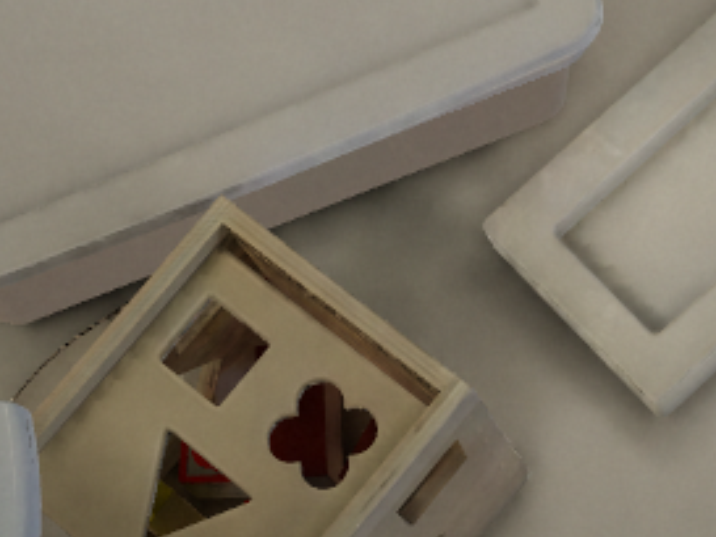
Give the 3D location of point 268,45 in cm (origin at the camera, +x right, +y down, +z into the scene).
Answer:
(-3.8, -9.6, 126.7)

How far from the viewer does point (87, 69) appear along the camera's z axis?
1.28m

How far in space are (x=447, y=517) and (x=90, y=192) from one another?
205 millimetres

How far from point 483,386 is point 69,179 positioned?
0.21 meters

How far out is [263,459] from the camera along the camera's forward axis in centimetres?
119.6

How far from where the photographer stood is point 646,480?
1291mm

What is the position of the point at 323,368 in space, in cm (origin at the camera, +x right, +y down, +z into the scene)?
(-1.4, 4.1, 120.2)

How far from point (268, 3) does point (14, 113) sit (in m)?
0.12

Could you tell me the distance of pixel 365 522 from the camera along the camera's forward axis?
1.17 meters

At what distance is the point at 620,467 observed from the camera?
1295 millimetres

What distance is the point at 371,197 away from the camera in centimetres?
136.1

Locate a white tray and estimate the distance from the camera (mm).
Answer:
(636, 226), 1316 mm

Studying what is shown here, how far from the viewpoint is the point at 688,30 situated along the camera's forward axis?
1.35 meters

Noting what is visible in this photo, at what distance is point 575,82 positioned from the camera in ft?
4.45
